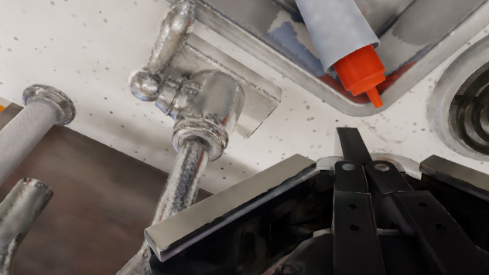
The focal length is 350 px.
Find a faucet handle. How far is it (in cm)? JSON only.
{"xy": [145, 81], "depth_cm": 22.8}
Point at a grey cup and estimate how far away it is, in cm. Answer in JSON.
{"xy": [343, 34], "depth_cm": 25.8}
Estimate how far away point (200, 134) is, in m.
0.223
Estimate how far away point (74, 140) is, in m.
0.327
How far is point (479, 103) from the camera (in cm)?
26.5
